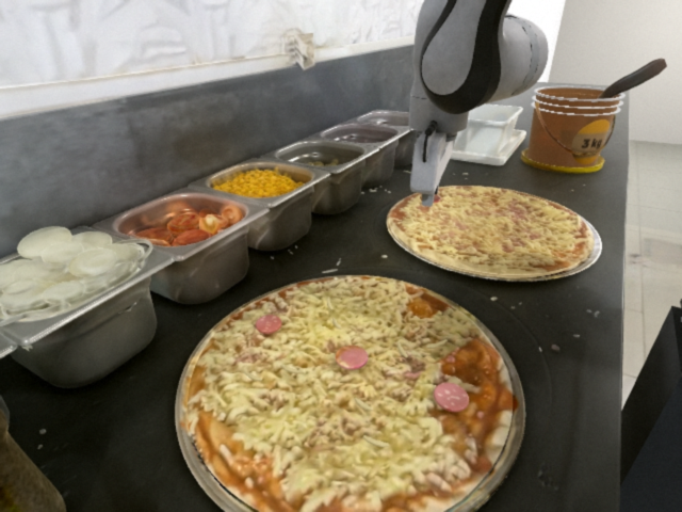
Seen from the camera, the raw pizza located at (515,241) lies at a depth of 67.3 centimeters.
The round pizza pan located at (209,482) lies at roughly 34.0 centimeters from the camera.
The distance between the lens and the spot at (429,104) is 58.9 centimeters.
How much farther the spot at (310,190) is than the spot at (427,362) from the camera: 24.1 centimeters.
